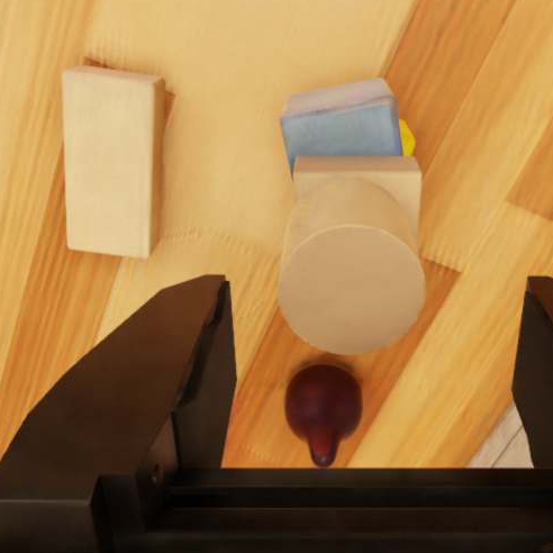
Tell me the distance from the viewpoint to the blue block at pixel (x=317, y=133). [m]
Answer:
0.147 metres
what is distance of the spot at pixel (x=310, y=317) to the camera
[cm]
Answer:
12.0 centimetres
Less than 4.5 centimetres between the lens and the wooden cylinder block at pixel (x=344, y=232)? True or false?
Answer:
false
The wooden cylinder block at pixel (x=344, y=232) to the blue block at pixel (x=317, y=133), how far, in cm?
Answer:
4.5 centimetres
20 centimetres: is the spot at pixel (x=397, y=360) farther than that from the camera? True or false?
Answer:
true
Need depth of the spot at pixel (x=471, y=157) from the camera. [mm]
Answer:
205 millimetres
